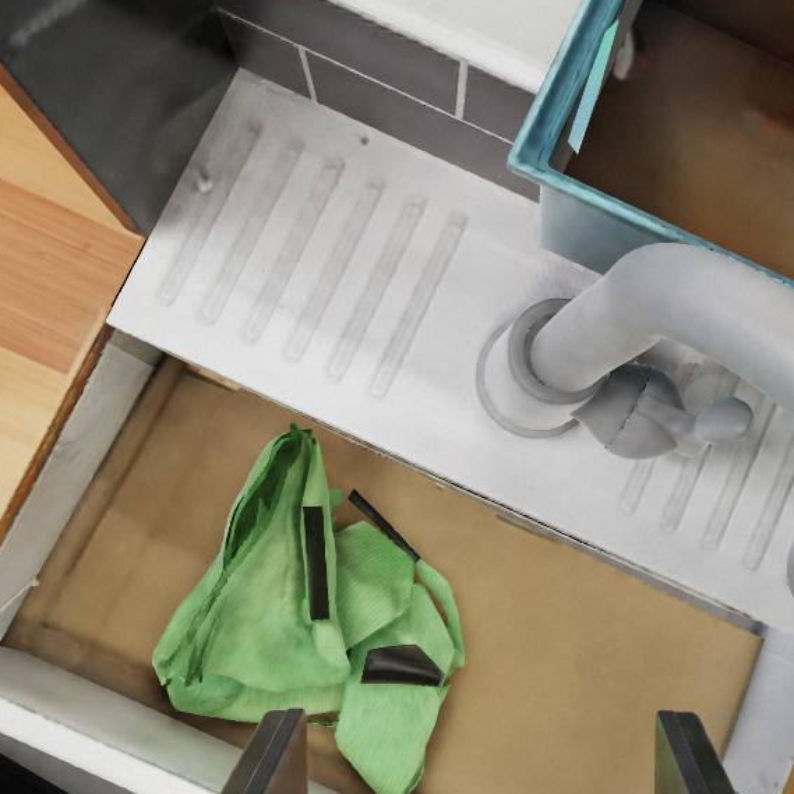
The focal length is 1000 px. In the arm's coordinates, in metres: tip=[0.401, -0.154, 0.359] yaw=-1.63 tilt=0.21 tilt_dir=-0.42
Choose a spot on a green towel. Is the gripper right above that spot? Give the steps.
Green towel: pixel (377, 632)
Going straight down, the gripper lands at: (440, 602)
Offset right in the image ≈ -0.029 m
Offset up in the image ≈ -0.013 m
Image right, in the arm's axes = (cos(yaw), sin(yaw)) = (cos(-1.63), sin(-1.63)) = (-0.059, -0.998)
Image up, in the arm's axes = (-sin(yaw), cos(yaw)) = (0.998, -0.059)
Move = offset right · image right + offset up · image up = -0.029 · (-0.059, -0.998) + (-0.013) · (0.998, -0.059) = (-0.011, 0.030) m
Target = tip + move = (0.401, -0.154) + (-0.011, 0.030) = (0.390, -0.124) m
Distance to move = √((-0.011)² + 0.030²) = 0.032 m
Lined up (within 0.02 m)? 0.032 ≥ 0.02, so no
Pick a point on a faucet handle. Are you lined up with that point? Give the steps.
Faucet handle: pixel (639, 434)
Going straight down, the gripper lands at: (440, 602)
Offset right in the image ≈ 0.064 m
Offset up in the image ≈ 0.069 m
Image right, in the arm's axes = (cos(yaw), sin(yaw)) = (cos(-1.63), sin(-1.63)) = (-0.059, -0.998)
Image up, in the arm's axes = (-sin(yaw), cos(yaw)) = (0.998, -0.059)
Move = offset right · image right + offset up · image up = 0.064 · (-0.059, -0.998) + 0.069 · (0.998, -0.059) = (0.065, -0.068) m
Target = tip + move = (0.401, -0.154) + (0.065, -0.068) = (0.466, -0.222) m
Distance to move = √(0.065² + (-0.068)²) = 0.094 m
Lined up (within 0.02 m)? 0.094 ≥ 0.02, so no
